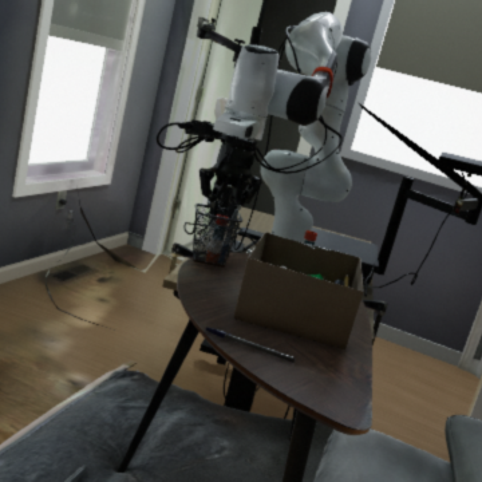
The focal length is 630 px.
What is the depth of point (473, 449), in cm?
128.3
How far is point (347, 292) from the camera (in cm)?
103.6
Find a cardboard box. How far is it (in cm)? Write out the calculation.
Location: (304, 300)
Opposite edges: (243, 273), (358, 305)
Size in pixels = √((358 - 243)² + (305 - 273)²) = 119 px
Physical size ≈ 19.8 cm
Depth = focal length · physical size / size in pixels = 630 · 19.8 / 119 = 104.8 cm
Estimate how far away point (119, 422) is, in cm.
153.9
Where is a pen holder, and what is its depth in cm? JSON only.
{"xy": [197, 257], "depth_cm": 132.1}
